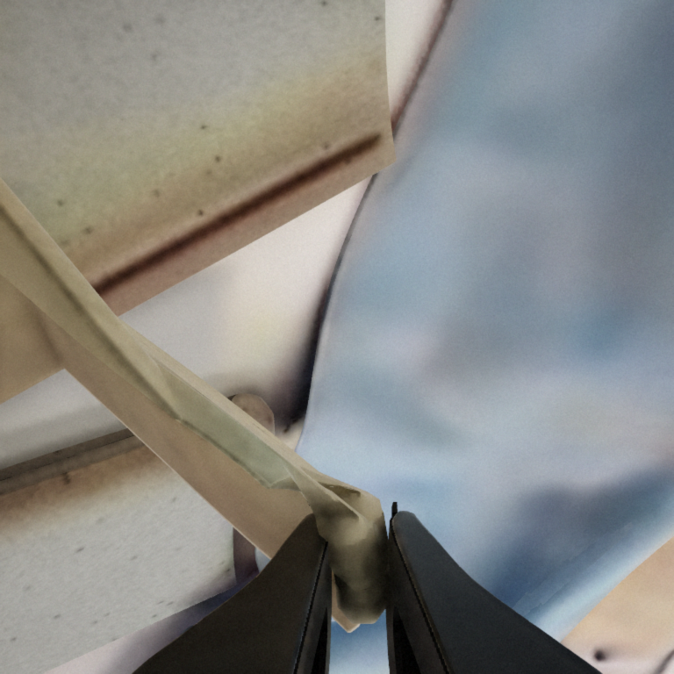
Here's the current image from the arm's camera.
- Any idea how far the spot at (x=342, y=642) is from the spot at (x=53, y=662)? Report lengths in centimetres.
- 15.2 cm
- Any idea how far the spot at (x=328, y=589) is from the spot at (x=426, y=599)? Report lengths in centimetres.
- 3.3 cm
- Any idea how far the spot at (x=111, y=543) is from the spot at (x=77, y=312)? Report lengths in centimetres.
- 19.5 cm
